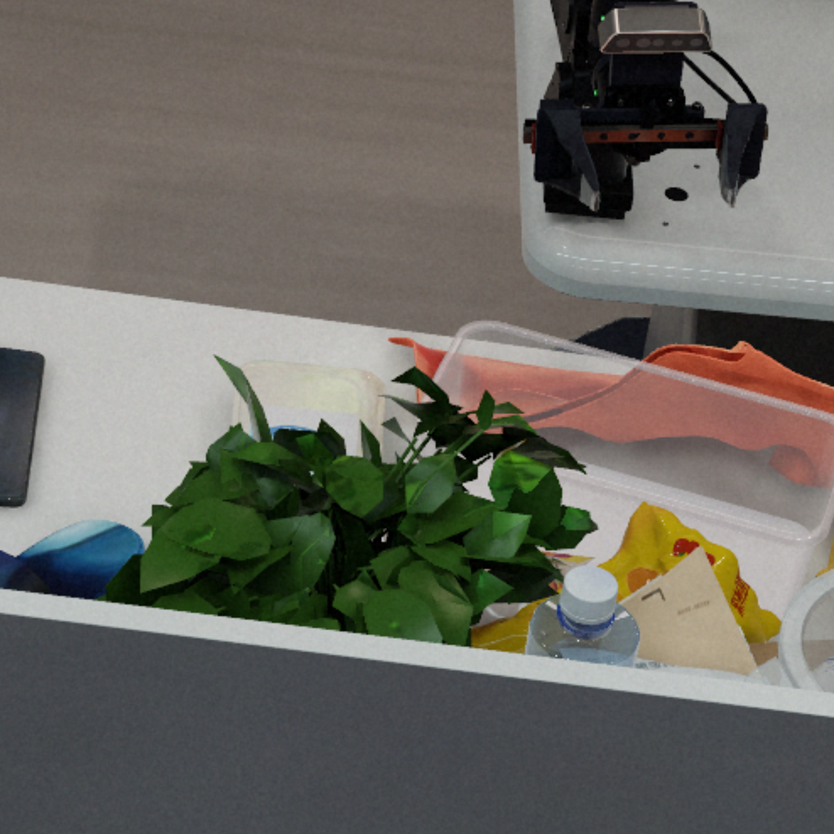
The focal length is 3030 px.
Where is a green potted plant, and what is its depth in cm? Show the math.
Pixel: (254, 566)
Opposite edges: (185, 475), (597, 526)
Size in pixels = √((597 − 185)² + (526 − 475)²) = 415 px
Physical size ≈ 23.2 cm
Distance = focal length × physical size / size in pixels = 3030 × 23.2 / 415 = 169.4 cm
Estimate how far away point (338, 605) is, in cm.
163.9
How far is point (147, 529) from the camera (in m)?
1.958
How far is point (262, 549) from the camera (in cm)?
164.1
